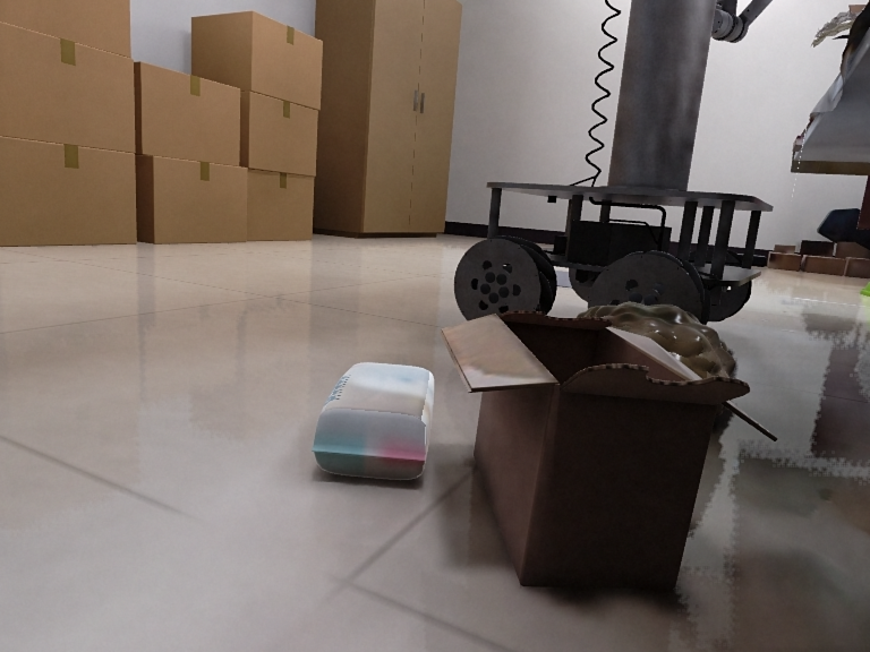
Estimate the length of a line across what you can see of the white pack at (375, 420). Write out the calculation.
True span ≈ 9.8 cm
Edges: (319, 414), (431, 426)
Span in pixels = √((431 - 319)² + (426 - 414)²) = 113 px
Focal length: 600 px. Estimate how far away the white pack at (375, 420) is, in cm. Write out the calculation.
Distance = focal length · true span / span in pixels = 600 · 9.8 / 113 = 52.0 cm
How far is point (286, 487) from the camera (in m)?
0.50
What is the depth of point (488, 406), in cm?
54.3
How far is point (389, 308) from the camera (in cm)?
140.6
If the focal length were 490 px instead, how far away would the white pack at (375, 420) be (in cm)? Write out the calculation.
Distance = focal length · true span / span in pixels = 490 · 9.8 / 113 = 42.5 cm
